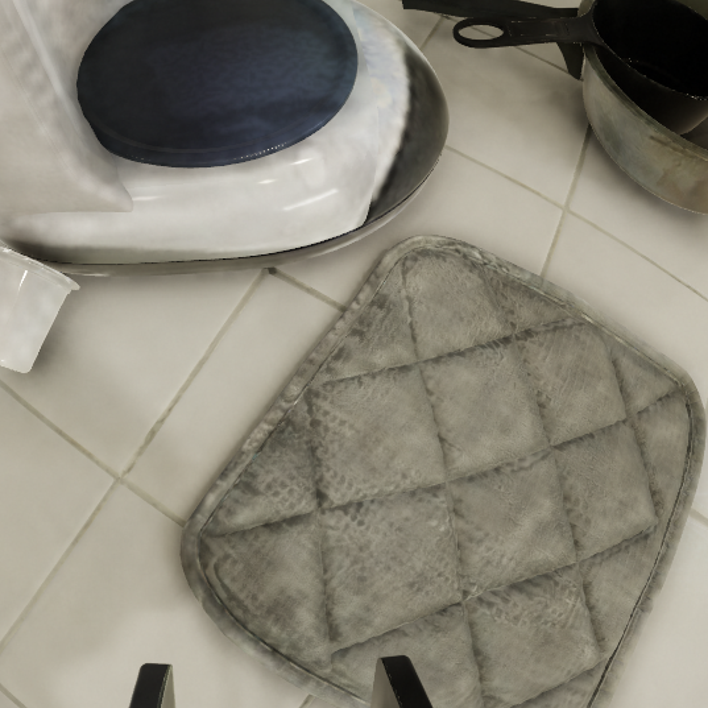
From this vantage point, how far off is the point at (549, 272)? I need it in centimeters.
25.4 cm
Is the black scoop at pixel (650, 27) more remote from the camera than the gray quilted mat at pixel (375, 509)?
Yes
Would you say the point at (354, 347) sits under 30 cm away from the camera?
Yes
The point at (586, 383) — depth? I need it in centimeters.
22.6 cm
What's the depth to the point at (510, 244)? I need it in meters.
0.257 m
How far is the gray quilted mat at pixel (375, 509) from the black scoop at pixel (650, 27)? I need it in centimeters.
31.9 cm
